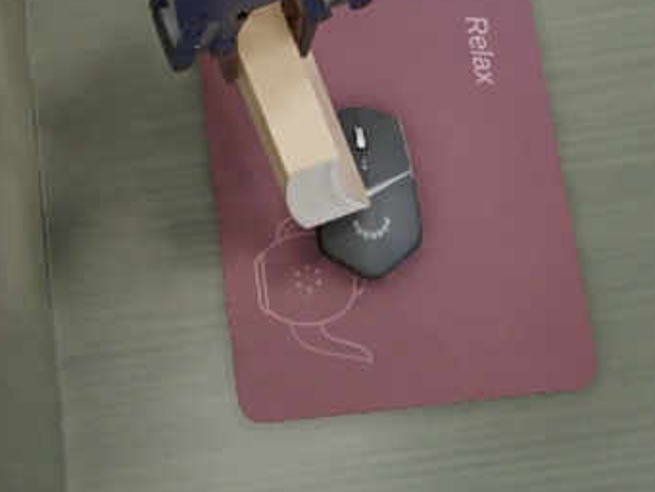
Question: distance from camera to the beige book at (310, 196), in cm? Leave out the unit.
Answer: 61.6

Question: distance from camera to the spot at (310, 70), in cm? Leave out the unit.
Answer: 69.6

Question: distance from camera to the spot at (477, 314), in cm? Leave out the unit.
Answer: 74.9

